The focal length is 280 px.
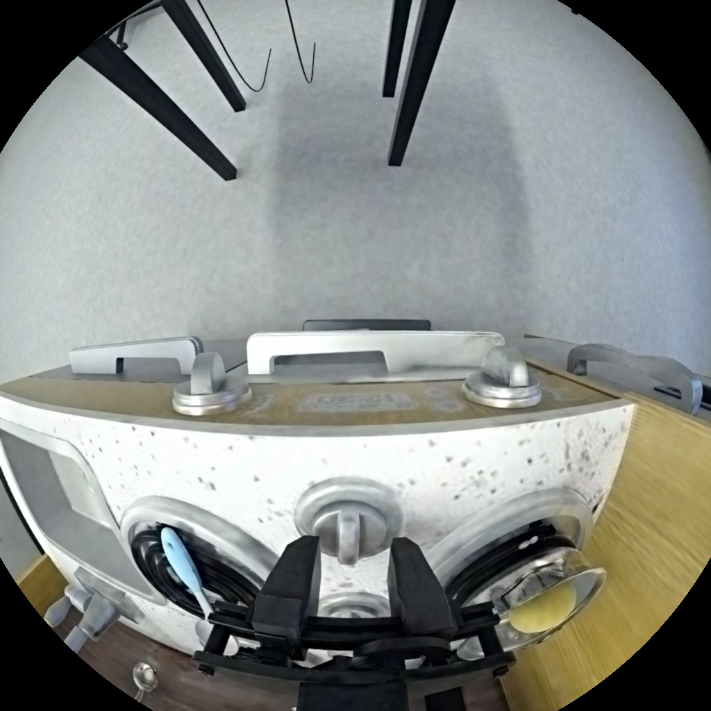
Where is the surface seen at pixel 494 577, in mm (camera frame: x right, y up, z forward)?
(75, -119, 105)

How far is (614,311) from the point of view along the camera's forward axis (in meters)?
0.691

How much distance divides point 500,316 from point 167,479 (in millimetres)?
788

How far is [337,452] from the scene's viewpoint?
0.377ft

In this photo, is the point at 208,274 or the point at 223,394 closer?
the point at 223,394

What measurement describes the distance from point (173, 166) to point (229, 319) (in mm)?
569

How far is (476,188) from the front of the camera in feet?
2.107

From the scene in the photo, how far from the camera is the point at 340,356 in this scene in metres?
0.403

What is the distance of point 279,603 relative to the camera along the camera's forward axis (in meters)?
0.063

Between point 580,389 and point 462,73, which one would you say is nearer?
point 580,389

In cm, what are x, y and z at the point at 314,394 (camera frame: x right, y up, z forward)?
(-2.7, -2.6, 18.4)

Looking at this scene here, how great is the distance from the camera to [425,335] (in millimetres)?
240

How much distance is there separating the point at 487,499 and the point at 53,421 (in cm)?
29.2

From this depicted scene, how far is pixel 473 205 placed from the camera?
65.1 cm

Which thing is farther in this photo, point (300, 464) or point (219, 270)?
point (219, 270)

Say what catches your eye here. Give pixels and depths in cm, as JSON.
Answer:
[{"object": "hob knob", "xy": [344, 521], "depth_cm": 10.2}, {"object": "panel knob", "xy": [214, 386], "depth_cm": 14.9}]

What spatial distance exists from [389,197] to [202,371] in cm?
68.1

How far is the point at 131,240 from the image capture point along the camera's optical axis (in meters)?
0.662
